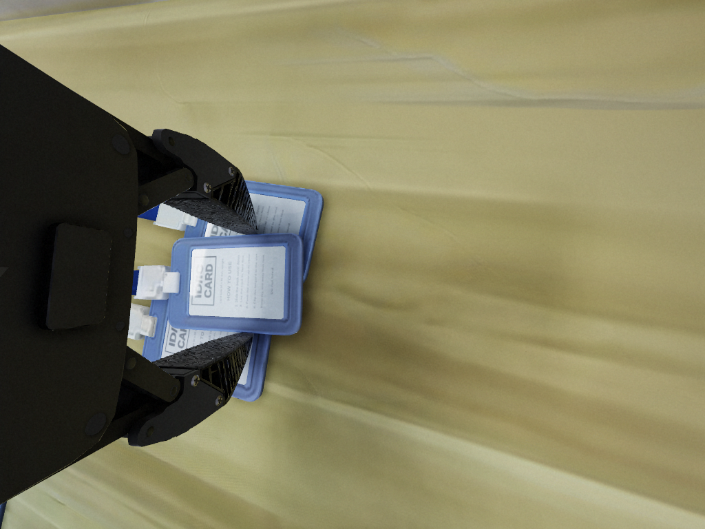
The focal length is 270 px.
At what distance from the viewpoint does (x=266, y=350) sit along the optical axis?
185 millimetres

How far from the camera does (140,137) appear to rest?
0.304ft

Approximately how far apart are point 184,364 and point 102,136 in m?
0.097

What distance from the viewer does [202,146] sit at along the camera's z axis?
0.118m

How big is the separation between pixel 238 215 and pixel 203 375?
3.29 inches

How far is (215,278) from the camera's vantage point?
19.4 cm

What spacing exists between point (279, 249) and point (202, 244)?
0.064 m

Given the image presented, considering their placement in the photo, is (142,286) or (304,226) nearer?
(304,226)

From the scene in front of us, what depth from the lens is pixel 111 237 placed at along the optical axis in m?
0.065

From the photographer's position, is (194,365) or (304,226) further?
(304,226)

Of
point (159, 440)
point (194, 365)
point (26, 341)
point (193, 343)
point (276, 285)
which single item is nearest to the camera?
point (26, 341)

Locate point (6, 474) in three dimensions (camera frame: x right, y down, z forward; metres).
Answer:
(-0.061, 0.037, 0.047)

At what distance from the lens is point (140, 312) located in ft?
0.701

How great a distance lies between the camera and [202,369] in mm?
120

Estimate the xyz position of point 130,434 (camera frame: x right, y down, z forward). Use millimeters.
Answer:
(-73, 56, 88)

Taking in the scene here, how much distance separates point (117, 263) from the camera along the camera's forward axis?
0.218 ft

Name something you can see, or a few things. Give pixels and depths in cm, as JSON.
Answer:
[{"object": "blue badge holder", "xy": [264, 275], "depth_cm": 18.4}]

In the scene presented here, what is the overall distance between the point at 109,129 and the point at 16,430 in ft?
0.211
